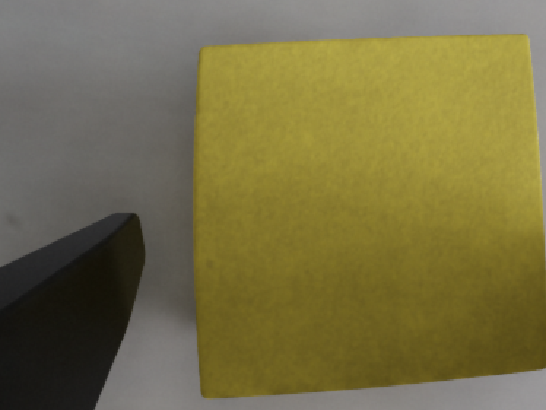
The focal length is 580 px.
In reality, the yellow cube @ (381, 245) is 6.1 cm wide.
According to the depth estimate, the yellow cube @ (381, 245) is 10.0 cm from the camera.
